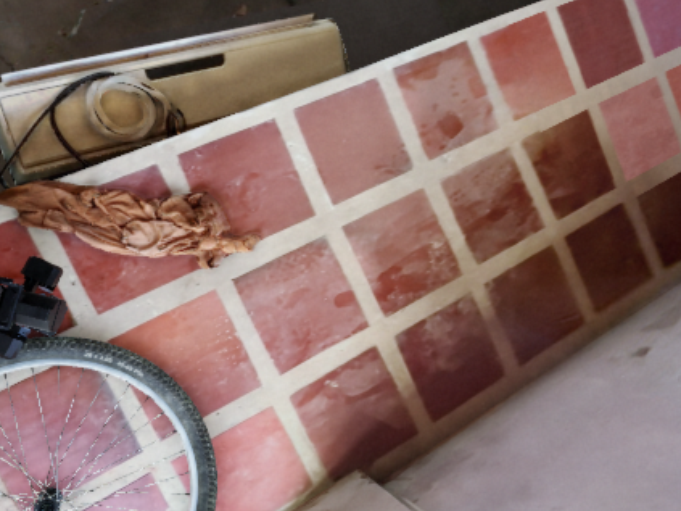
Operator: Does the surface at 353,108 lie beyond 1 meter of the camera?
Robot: Yes.
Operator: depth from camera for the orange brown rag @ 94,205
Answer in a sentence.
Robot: Judging by eye, the orange brown rag @ 94,205 is 1.39 meters from the camera.
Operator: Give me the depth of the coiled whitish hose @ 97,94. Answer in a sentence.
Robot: The distance between the camera and the coiled whitish hose @ 97,94 comes out to 1.64 meters.
